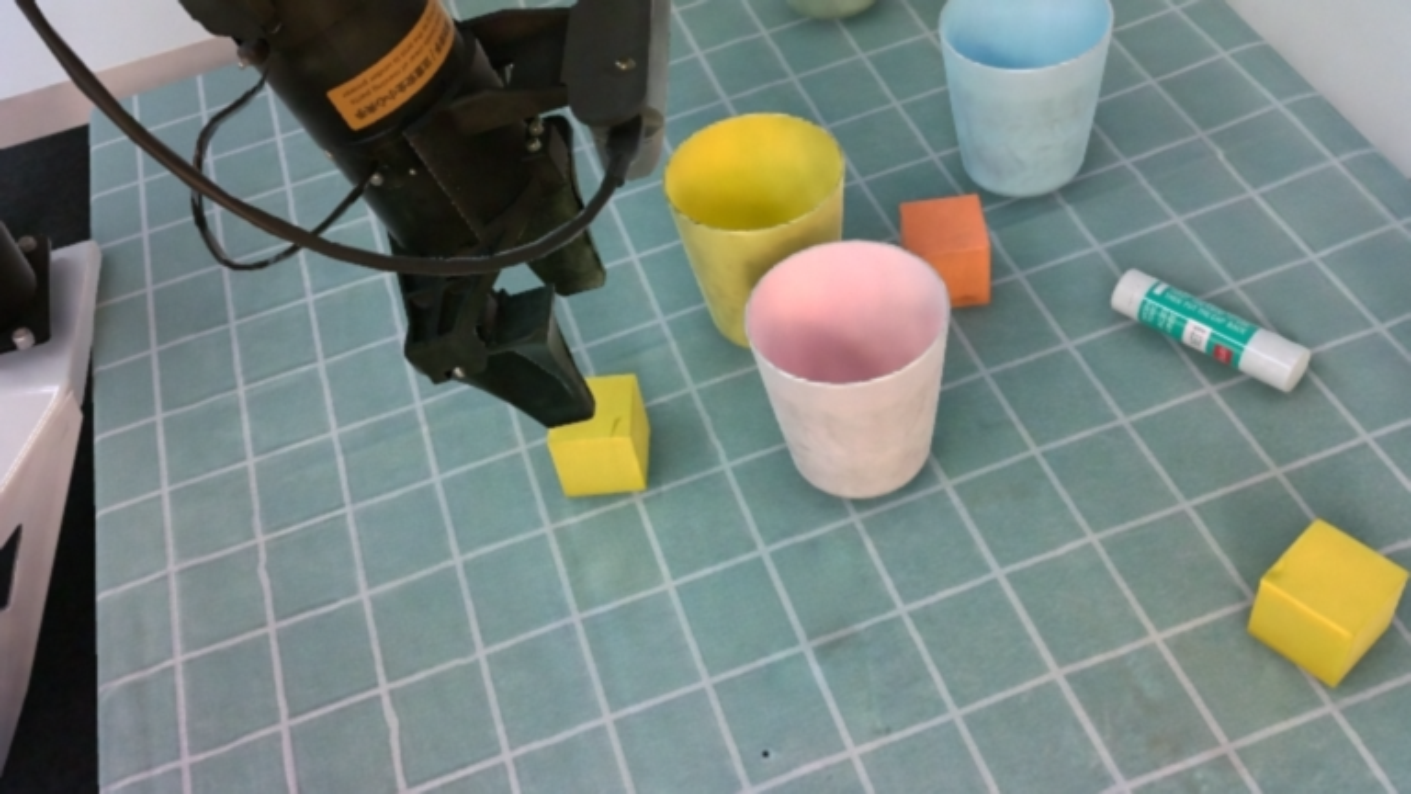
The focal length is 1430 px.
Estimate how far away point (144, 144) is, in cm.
34.0
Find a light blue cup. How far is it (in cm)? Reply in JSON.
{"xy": [1000, 70], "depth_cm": 60.9}
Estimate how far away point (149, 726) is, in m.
0.55
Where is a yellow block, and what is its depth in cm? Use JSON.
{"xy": [1351, 596], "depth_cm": 47.4}
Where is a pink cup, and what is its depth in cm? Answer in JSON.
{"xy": [825, 337], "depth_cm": 58.3}
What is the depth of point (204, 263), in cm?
73.5
